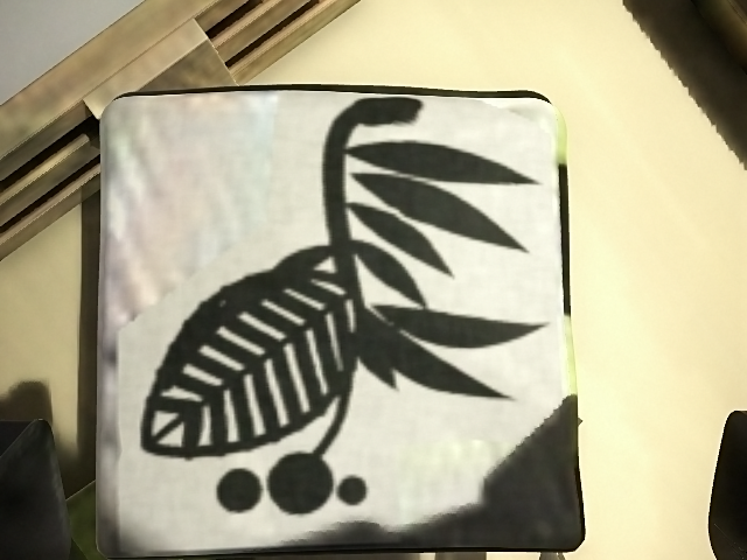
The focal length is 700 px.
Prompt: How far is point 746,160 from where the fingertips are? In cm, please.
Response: 14.7 centimetres.

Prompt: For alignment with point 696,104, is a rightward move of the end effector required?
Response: Yes.

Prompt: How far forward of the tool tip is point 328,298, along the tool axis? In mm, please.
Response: 14 millimetres.

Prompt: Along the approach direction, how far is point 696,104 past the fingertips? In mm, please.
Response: 108 millimetres.

